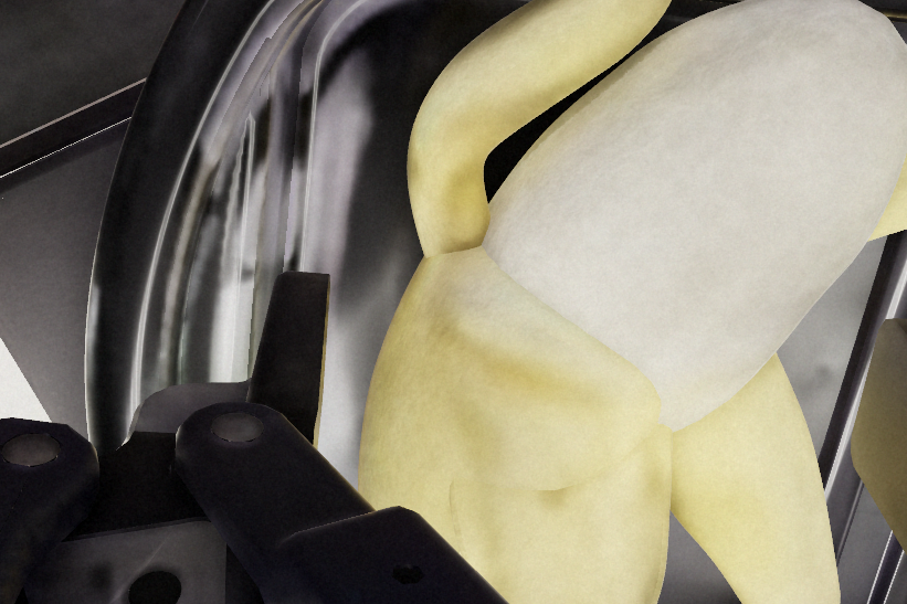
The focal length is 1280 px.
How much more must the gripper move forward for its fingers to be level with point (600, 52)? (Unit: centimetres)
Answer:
roughly 0.8 cm
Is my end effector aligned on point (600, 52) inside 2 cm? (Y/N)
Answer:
N
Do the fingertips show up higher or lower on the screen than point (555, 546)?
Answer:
higher
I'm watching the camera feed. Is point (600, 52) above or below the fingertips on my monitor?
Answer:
above
